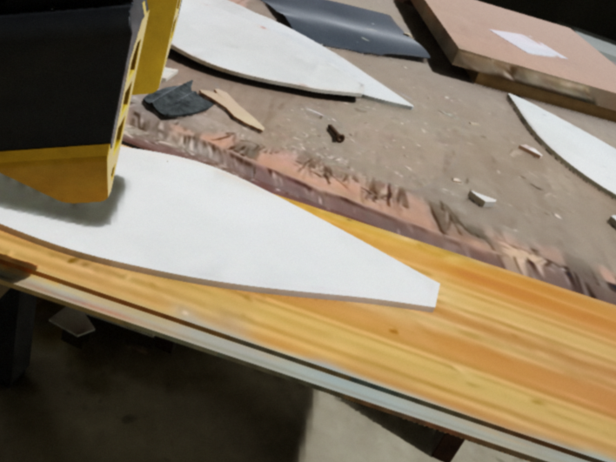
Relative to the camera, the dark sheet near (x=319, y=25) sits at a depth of 59.4 centimeters.
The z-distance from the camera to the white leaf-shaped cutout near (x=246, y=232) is 27.7 centimeters.
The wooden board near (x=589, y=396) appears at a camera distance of 25.5 centimeters.
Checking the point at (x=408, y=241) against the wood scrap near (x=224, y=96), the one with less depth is the point at (x=408, y=241).
